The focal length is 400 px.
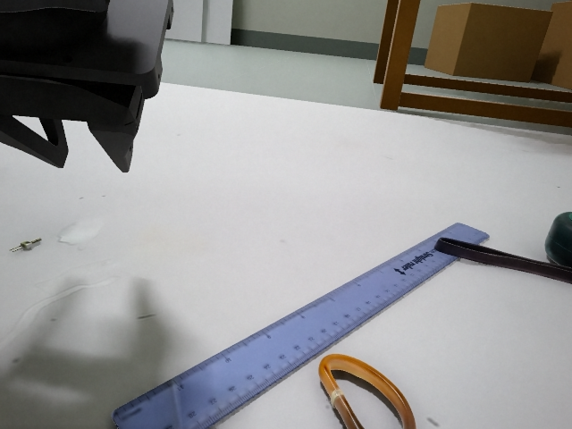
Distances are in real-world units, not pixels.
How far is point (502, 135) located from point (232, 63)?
3.569ft

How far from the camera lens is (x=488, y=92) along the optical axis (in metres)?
1.314

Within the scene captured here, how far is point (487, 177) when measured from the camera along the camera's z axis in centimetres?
50.1

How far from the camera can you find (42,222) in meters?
0.299

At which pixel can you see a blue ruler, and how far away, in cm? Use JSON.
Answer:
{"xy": [241, 368], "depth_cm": 18.8}

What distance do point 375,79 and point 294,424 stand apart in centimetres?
133.2

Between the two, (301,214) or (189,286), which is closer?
(189,286)

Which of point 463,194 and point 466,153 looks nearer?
point 463,194

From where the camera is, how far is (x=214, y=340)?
0.676ft

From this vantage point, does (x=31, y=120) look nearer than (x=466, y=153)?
Yes

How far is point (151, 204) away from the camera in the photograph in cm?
34.4

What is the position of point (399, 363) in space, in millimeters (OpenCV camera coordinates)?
(58, 76, 203)

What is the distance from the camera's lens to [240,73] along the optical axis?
1.253 m

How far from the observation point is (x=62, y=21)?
0.143 meters

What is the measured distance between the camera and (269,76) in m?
1.258

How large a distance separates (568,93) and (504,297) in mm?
1341

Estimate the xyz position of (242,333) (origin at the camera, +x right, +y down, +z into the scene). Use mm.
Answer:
(-23, 64, 212)

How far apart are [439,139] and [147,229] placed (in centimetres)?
52.9
